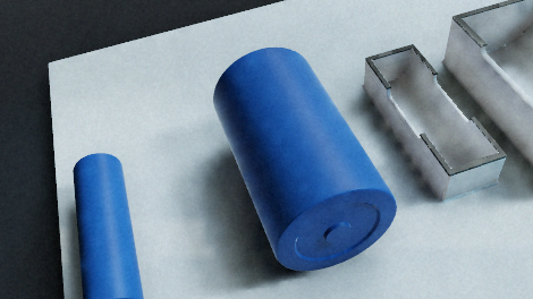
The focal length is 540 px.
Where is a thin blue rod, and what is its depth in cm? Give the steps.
Pixel: (106, 251)
Edge pixels: (78, 242), (133, 238)
Span in pixels = sqrt((133 - 78)**2 + (242 - 238)**2) = 55 px
Physical span ~ 1.4 cm
Depth = focal length * physical span / span in pixels = 540 * 1.4 / 55 = 13.7 cm
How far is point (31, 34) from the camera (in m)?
0.241
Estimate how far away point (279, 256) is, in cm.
13.2
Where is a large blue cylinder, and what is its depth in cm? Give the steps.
Pixel: (254, 100)
Edge pixels: (231, 64), (354, 256)
Span in pixels = sqrt((354 - 231)**2 + (256 - 64)**2) = 228 px
Physical span ~ 6.5 cm
Depth = focal length * physical span / span in pixels = 540 * 6.5 / 228 = 15.4 cm
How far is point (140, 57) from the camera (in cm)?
21.4
